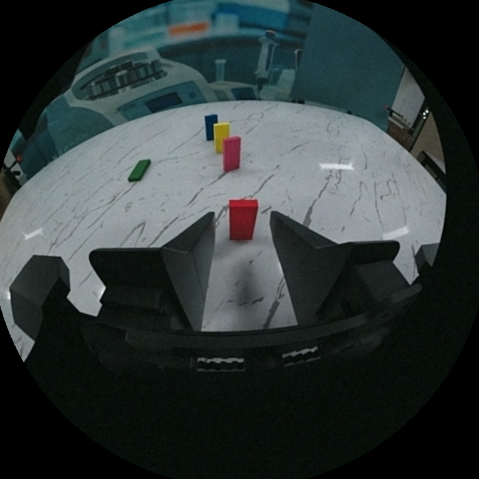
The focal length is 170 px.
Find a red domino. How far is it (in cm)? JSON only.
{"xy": [239, 212], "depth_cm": 11.5}
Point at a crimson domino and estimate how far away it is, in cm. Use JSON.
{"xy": [230, 153], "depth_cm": 17.5}
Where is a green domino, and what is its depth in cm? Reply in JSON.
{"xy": [133, 176], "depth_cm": 18.4}
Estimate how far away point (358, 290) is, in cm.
4.1
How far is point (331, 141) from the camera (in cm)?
27.6
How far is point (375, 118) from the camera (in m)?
0.649
